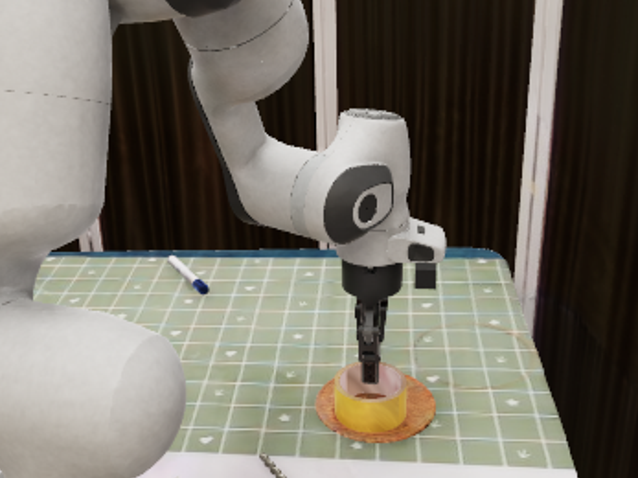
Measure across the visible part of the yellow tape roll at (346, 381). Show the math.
True size ≈ 8.7 cm
Edges: (335, 397), (405, 397)
Size in the image = 405 − 335 = 70 px
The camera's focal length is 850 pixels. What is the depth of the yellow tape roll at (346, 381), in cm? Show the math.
Depth = focal length × true size / size in the image = 850 × 8.7 / 70 = 105.6 cm
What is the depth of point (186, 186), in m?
1.985
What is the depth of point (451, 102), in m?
1.717
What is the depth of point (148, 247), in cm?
201.6
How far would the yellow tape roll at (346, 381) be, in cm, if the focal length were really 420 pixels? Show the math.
Depth = focal length × true size / size in the image = 420 × 8.7 / 70 = 52.2 cm
